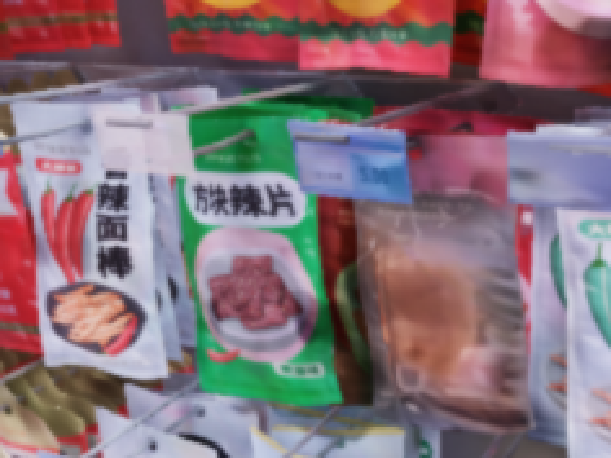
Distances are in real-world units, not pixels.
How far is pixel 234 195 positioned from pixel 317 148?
0.721 ft

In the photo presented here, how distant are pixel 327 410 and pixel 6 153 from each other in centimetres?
40.7

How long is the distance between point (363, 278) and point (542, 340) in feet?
0.50

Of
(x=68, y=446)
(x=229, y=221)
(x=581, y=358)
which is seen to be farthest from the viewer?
(x=68, y=446)

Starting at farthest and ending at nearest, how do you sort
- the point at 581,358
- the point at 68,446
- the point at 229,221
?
the point at 68,446, the point at 229,221, the point at 581,358

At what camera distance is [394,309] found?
28.36 inches

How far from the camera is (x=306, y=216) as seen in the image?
754 mm

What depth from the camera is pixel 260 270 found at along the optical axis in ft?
2.56

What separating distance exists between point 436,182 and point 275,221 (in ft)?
0.51

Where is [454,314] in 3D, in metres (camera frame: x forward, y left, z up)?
(0.695, -0.116, -0.066)

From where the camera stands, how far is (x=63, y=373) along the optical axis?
1.02 meters

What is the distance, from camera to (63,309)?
2.968ft

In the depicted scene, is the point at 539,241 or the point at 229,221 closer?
the point at 539,241

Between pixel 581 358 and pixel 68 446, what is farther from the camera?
pixel 68 446

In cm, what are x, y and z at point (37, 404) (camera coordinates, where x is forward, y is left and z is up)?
(97.8, 28.6, -19.0)

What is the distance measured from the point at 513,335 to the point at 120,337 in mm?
395

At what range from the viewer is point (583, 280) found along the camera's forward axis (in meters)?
0.66

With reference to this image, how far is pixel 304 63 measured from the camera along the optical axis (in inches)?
32.78

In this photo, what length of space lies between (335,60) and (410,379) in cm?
28.3

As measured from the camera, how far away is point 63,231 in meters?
0.89

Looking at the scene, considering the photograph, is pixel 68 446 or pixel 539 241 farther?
pixel 68 446

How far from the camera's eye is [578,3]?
609mm

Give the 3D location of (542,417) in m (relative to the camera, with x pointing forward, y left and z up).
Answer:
(0.742, -0.199, -0.159)
